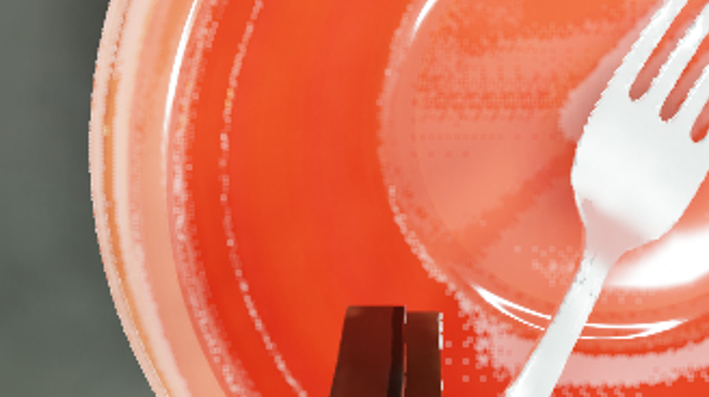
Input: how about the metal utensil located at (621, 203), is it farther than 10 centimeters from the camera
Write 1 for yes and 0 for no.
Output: 1
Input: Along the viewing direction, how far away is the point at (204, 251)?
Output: approx. 18.7 centimeters
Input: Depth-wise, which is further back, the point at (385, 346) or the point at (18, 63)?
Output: the point at (18, 63)
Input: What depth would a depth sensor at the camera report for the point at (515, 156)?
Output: approx. 22.3 centimeters
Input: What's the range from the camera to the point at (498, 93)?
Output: approx. 21.9 centimeters
